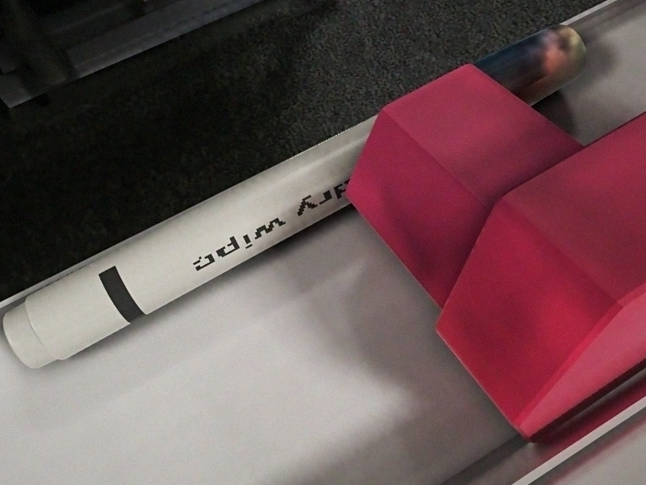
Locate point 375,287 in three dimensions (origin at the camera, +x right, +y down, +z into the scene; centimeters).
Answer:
(1.1, 1.0, 11.8)

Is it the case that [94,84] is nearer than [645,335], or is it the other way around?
[645,335]

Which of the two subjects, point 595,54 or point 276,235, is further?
point 595,54

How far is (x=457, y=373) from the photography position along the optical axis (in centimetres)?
11.2

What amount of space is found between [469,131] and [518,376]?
39 millimetres

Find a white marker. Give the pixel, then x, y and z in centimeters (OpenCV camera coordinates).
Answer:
(57, 329), at (-4.9, 1.6, 9.9)

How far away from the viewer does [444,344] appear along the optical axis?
11.4cm

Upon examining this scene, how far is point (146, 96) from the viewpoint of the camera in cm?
90.8

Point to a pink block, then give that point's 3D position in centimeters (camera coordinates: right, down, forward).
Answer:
(584,253), at (2.9, 0.1, 6.2)

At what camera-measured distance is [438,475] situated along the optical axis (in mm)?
105

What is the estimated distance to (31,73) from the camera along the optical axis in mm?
809

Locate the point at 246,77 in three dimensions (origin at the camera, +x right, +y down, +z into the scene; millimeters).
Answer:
(-131, -284, 924)

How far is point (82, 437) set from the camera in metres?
0.11

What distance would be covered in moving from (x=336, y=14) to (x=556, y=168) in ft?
3.25

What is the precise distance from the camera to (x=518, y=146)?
0.09 m

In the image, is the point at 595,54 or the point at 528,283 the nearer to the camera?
the point at 528,283

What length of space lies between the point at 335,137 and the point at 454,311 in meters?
0.05

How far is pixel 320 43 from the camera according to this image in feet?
3.12

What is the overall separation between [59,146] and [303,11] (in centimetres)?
48.8
